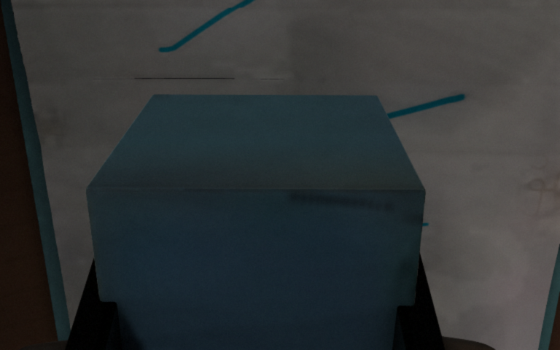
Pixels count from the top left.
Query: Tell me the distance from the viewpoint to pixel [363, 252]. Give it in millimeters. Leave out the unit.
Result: 112
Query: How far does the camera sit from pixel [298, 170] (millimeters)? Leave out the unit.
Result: 115
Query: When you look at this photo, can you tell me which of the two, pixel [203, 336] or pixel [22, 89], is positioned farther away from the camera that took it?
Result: pixel [22, 89]
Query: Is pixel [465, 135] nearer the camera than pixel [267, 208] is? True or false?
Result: False.
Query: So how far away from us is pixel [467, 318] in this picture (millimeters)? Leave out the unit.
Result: 272
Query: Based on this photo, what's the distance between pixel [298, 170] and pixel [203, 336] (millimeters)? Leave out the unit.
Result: 37
